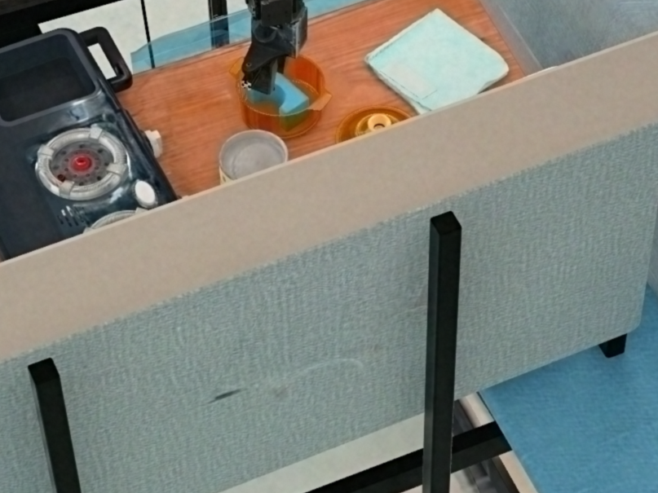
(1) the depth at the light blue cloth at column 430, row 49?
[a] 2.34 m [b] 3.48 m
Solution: [a] 2.34 m
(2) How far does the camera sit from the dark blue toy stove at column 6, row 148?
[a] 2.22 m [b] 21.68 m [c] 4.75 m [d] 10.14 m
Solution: [a] 2.22 m
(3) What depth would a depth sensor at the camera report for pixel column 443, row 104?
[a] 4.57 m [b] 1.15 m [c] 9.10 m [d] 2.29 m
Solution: [d] 2.29 m
